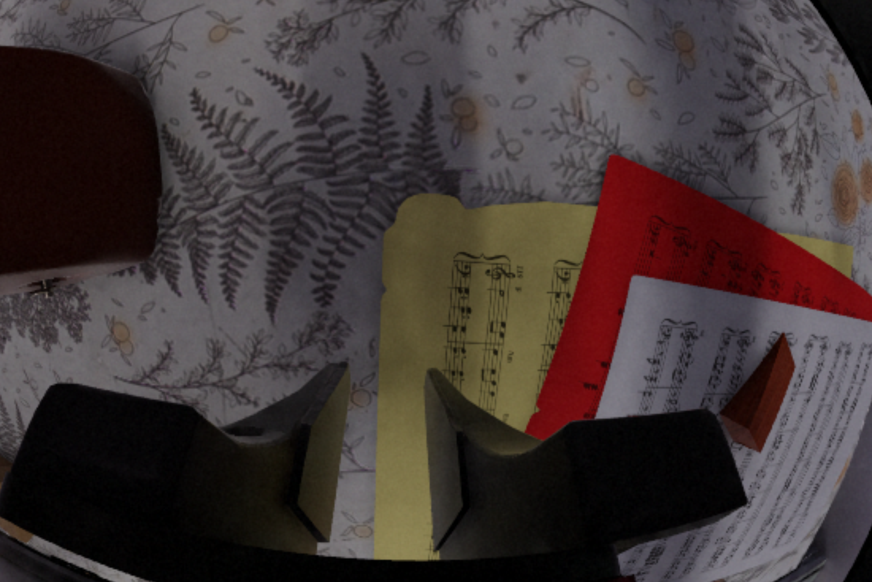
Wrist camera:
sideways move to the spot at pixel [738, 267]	Right: 16.7 cm
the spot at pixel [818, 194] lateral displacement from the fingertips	Right: 24.6 cm
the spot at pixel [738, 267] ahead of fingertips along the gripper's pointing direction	3.5 cm
